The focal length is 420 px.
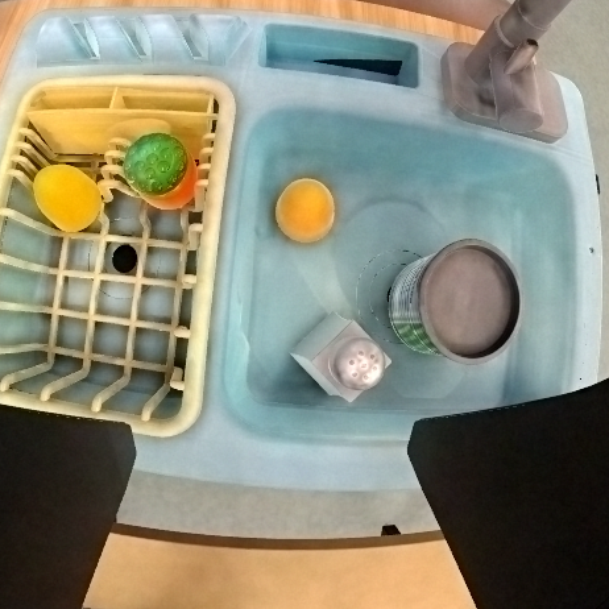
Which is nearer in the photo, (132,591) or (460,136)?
(460,136)

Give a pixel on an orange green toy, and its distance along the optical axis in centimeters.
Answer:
(149, 165), 18.1 centimeters

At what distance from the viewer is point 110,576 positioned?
0.30 metres

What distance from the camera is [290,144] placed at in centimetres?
24.2

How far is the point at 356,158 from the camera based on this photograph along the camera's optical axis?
0.25 meters

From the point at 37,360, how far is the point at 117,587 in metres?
0.24

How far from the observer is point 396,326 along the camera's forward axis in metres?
0.26

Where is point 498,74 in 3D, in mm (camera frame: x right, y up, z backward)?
(102, 112, -174)

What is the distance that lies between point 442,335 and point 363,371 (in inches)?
2.27

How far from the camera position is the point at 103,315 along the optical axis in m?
0.23

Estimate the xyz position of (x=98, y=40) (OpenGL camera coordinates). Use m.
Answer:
(-0.110, 0.143, -0.175)

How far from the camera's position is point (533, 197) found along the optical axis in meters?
0.26

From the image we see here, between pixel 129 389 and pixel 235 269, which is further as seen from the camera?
pixel 129 389

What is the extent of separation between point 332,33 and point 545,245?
19.2 centimetres

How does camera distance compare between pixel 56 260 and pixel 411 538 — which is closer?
pixel 56 260

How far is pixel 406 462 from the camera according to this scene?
0.20 metres

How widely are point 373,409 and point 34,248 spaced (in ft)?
0.77

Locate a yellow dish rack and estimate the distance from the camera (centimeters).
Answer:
(85, 114), 18.6 centimeters

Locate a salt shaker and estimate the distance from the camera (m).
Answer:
(328, 351), 0.201 m

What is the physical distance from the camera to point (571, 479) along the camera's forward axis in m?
0.05
